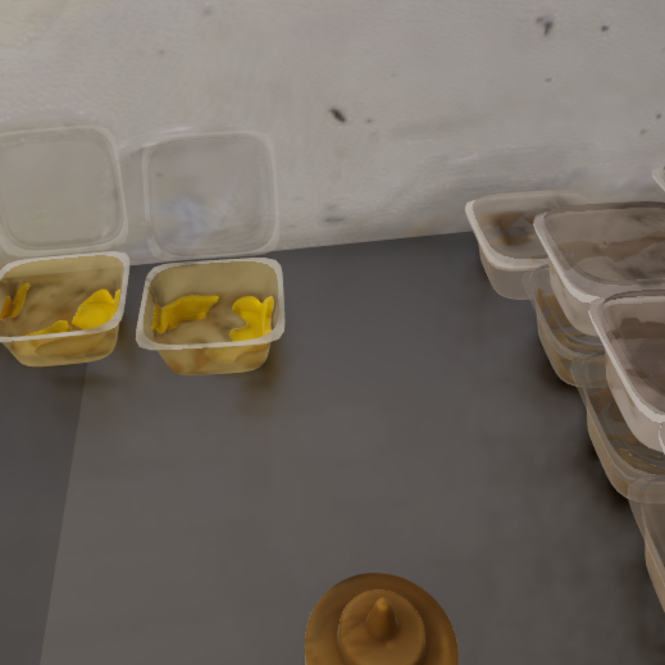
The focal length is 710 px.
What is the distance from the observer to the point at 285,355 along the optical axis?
2.103ft

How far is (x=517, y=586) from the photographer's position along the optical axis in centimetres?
48.3

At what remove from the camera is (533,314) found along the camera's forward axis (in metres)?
0.681

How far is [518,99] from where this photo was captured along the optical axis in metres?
0.692

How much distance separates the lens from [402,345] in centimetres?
65.1

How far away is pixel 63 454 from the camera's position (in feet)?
1.833

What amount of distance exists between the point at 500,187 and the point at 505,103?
0.096 meters

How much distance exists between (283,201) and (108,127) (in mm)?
189

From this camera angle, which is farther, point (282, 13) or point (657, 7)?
point (657, 7)

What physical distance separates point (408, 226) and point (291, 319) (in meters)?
0.185

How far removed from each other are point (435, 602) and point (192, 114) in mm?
504

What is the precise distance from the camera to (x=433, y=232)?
0.784 metres

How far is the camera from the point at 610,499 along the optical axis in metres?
0.533

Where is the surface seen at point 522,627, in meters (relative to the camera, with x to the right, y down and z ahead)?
(0.117, 0.183, 0.464)

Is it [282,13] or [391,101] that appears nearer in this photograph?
[282,13]

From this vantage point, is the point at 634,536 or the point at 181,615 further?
the point at 634,536

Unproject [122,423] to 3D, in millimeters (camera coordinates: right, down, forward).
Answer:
(-174, 75, 582)
